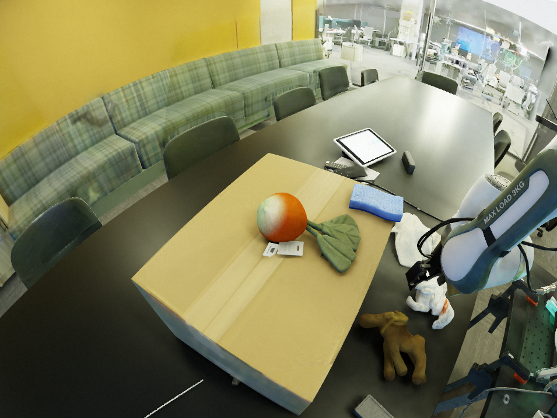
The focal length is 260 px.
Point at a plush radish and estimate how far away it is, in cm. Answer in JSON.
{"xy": [276, 226], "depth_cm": 42.9}
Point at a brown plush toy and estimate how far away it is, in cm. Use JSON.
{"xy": [395, 329], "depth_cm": 55.5}
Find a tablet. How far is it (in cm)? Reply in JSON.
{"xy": [363, 153], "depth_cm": 108.5}
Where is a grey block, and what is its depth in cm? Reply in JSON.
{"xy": [369, 415], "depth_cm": 45.9}
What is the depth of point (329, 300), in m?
0.39
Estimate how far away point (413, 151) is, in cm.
120.8
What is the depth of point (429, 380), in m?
0.52
